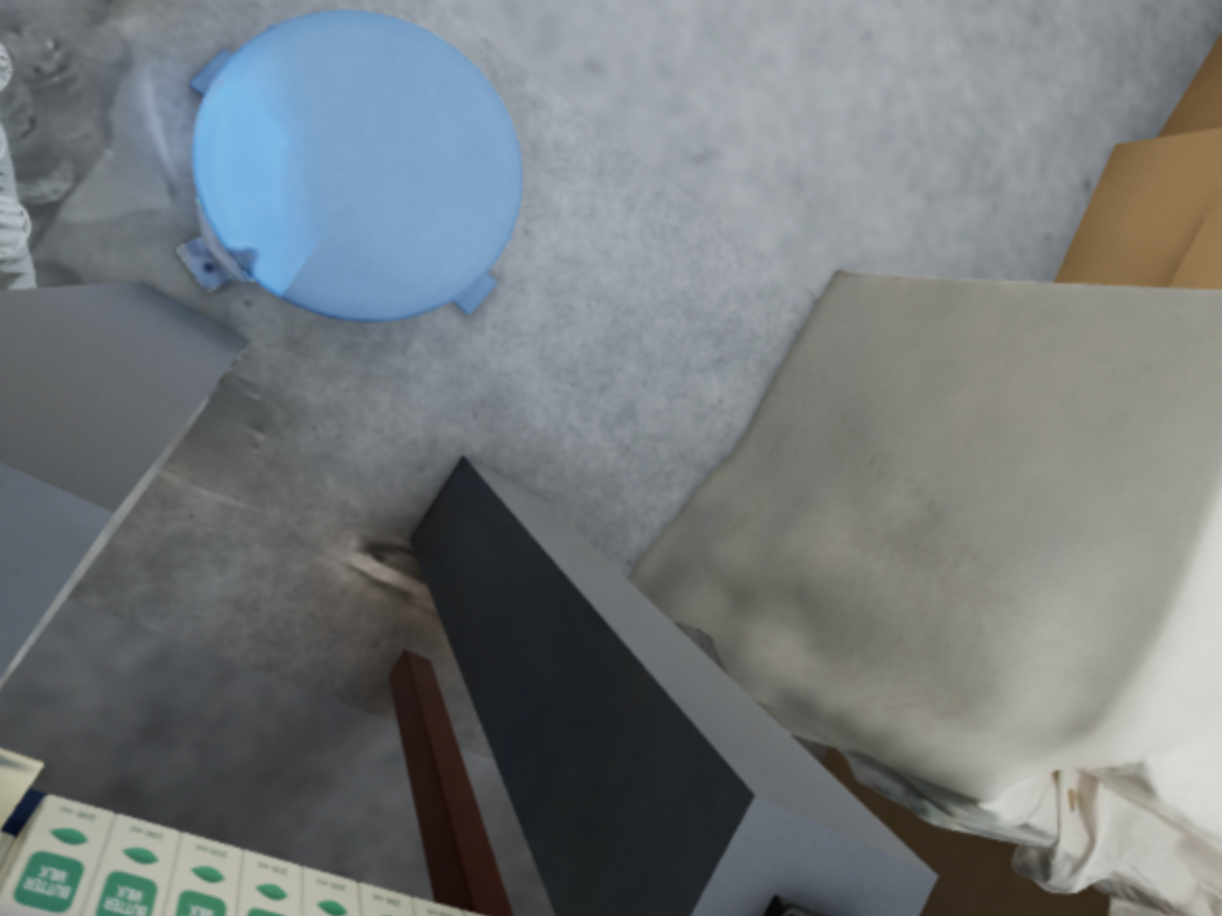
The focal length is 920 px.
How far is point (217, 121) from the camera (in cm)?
90.3
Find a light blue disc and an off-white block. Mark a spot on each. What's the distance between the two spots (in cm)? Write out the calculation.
Light blue disc: pixel (298, 138), depth ≈ 93.5 cm
Off-white block: pixel (1073, 623), depth ≈ 87.9 cm
Difference in the image plane ≈ 90.1 cm
Depth difference = 93.5 − 87.9 = 5.6 cm
Total distance = √(difference in the image plane² + depth difference²) = √(90.1² + 5.6²) = 90.3 cm
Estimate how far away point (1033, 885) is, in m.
1.24
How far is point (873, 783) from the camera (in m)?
1.00
